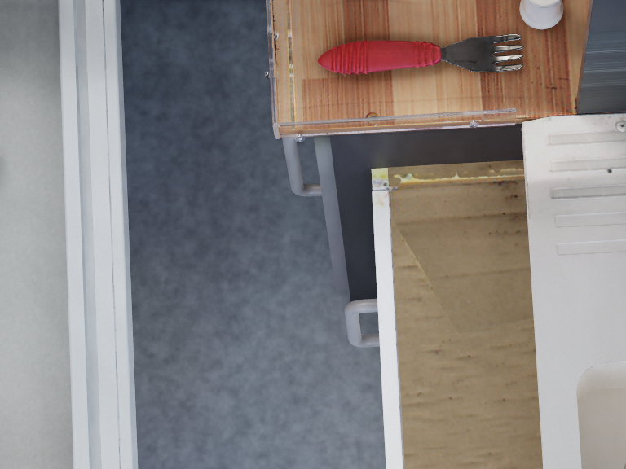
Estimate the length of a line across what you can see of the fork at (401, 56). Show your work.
Actual span ≈ 12.1 cm
Opposite edges: (318, 60), (494, 53)
Span in pixels = √((494 − 318)² + (60 − 53)²) = 176 px
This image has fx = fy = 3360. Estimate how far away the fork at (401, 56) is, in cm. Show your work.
Distance = focal length × actual span ÷ span in pixels = 3360 × 12.1 ÷ 176 = 231.0 cm
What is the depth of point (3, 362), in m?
2.301
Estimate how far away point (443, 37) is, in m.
2.309
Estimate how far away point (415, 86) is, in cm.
230.0
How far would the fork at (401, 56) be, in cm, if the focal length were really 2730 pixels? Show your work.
Distance = focal length × actual span ÷ span in pixels = 2730 × 12.1 ÷ 176 = 187.7 cm
